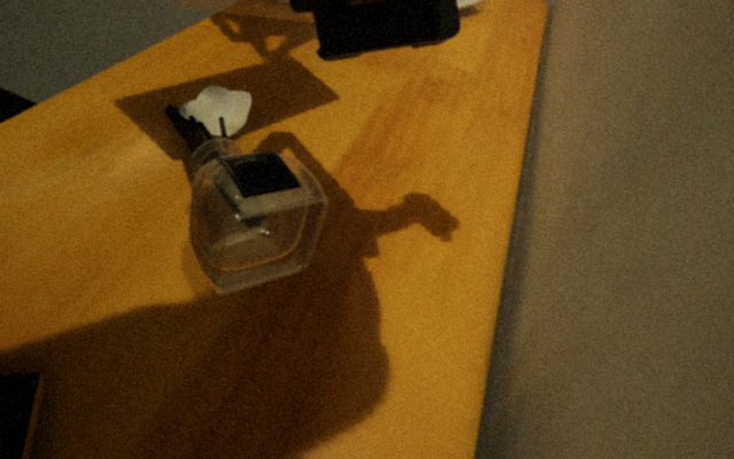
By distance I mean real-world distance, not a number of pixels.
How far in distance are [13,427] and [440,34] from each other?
0.223 m

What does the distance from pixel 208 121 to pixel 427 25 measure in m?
0.162

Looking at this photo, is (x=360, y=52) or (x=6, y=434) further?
(x=360, y=52)

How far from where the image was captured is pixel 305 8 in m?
0.233

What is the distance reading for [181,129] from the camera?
12.16 inches

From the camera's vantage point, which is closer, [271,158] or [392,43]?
[392,43]

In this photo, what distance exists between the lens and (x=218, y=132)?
1.081ft

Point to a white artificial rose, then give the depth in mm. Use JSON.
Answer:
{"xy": [231, 113], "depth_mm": 327}

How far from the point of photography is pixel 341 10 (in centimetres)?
21.1

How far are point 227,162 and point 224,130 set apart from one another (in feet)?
0.259

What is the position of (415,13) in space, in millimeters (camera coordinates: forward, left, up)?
(222, -21, 94)

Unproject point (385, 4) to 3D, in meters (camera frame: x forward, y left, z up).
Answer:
(0.217, -0.008, 0.096)

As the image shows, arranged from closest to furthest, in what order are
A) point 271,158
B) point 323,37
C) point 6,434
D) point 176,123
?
1. point 6,434
2. point 323,37
3. point 271,158
4. point 176,123

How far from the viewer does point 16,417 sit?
176 mm

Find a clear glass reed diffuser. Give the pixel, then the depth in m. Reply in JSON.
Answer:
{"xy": [248, 214], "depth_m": 0.217}

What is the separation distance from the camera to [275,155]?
24.9 cm

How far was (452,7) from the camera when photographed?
0.227 m

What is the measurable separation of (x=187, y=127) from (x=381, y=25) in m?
0.148

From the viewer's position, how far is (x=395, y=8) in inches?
8.59
